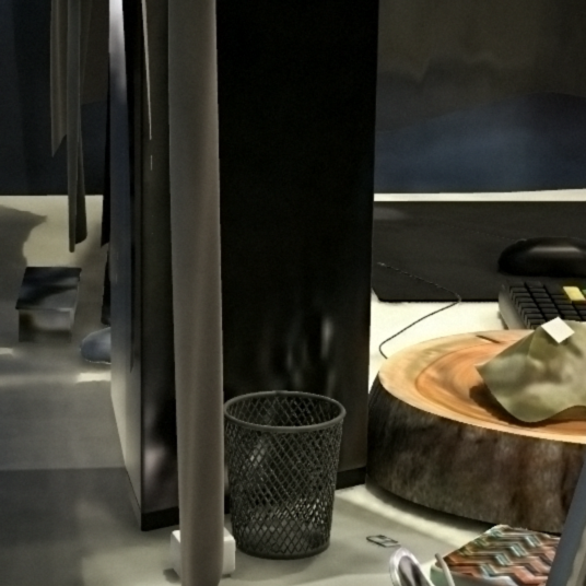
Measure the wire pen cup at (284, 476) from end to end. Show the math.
True span: about 12.6 cm
Edge pixels: (284, 391), (284, 559)
Span in the image = 559 - 391 = 168 px
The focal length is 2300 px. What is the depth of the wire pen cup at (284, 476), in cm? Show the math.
Distance from the camera = focal length * true span / span in the image = 2300 * 12.6 / 168 = 172.5 cm
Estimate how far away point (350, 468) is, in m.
1.747
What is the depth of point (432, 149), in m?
2.881
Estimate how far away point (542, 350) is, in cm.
171.1
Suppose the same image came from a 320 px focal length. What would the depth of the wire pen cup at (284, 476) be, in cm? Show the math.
Distance from the camera = focal length * true span / span in the image = 320 * 12.6 / 168 = 24.0 cm
